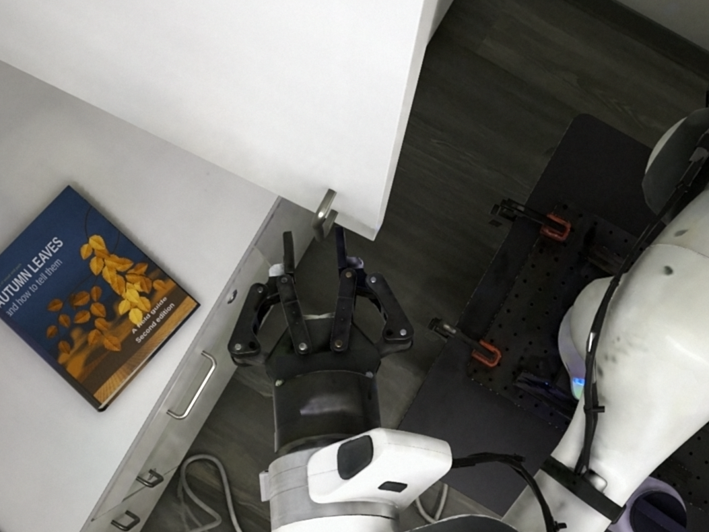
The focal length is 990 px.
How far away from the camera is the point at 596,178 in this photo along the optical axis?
1.50 metres

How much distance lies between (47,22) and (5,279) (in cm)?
78.3

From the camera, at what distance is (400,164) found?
7.429 ft

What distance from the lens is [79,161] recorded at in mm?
1380

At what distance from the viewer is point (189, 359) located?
1.41m

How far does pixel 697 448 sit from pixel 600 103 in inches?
41.05

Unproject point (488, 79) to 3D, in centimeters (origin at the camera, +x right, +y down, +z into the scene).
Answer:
(30.7, -42.7, 228.3)

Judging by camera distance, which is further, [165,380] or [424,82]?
[424,82]

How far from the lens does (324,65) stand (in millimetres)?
404

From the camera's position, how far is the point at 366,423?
679 mm

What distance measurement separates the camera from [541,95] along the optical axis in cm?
228.1

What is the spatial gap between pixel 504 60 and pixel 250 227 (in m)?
1.12

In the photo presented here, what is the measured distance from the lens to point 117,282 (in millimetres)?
1322

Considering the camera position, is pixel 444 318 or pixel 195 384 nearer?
pixel 195 384

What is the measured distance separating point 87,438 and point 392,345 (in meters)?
0.75

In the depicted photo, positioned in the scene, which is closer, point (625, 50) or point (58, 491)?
point (58, 491)

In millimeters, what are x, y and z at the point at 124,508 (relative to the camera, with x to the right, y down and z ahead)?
(-381, 401, 1642)
